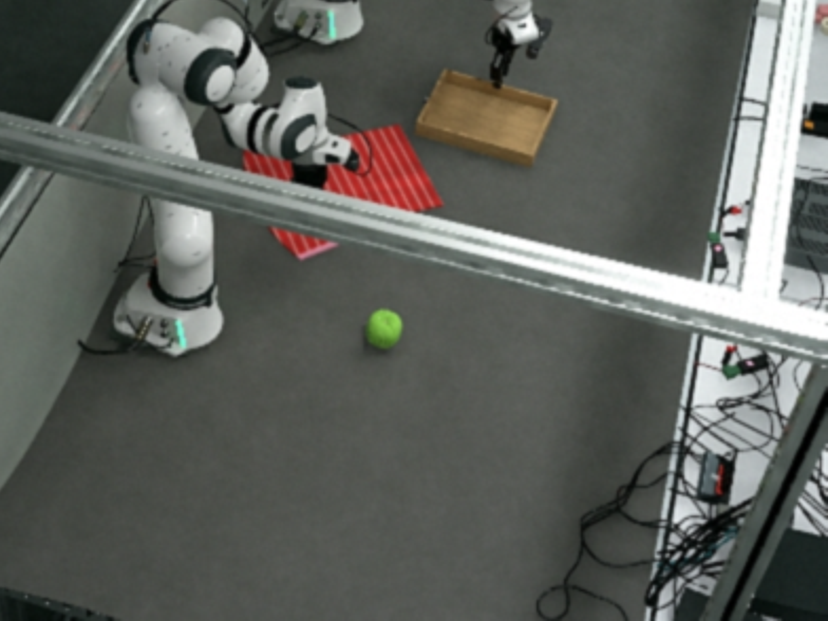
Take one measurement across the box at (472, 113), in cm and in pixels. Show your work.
Actual size ≈ 29.8 cm
Edge pixels: (424, 99), (544, 134)
Size in pixels = √((544 − 424)² + (134 − 99)²) = 125 px
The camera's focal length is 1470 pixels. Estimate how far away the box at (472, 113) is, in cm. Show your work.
Depth = focal length × actual size / size in pixels = 1470 × 29.8 / 125 = 350.4 cm
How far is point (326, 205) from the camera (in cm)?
164.9
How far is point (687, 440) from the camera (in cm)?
289.9
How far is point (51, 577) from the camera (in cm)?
265.1
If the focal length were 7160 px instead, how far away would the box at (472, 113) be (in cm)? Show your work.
Depth = focal length × actual size / size in pixels = 7160 × 29.8 / 125 = 1706.9 cm
